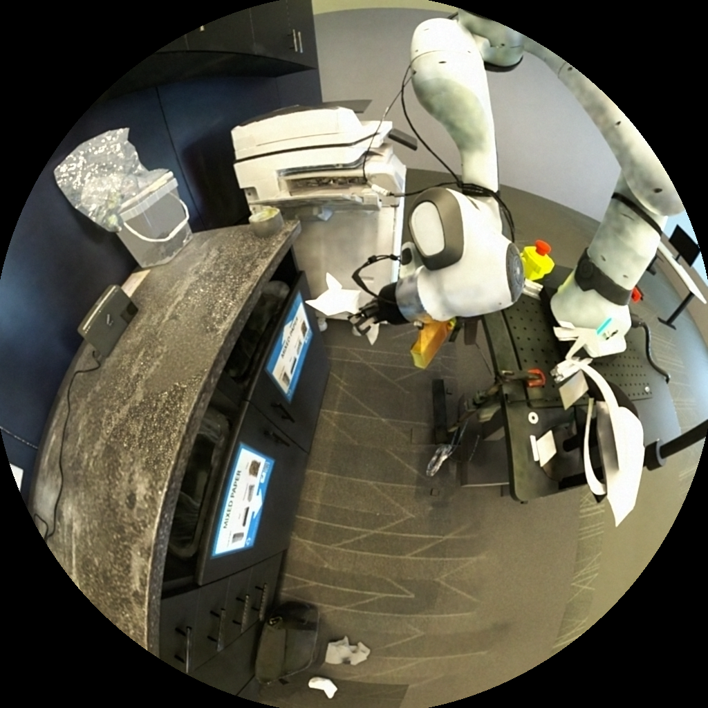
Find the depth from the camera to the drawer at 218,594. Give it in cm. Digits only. 33.3
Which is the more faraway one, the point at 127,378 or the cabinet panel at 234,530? cabinet panel at 234,530
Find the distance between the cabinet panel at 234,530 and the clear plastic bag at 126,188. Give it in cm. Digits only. 93.5
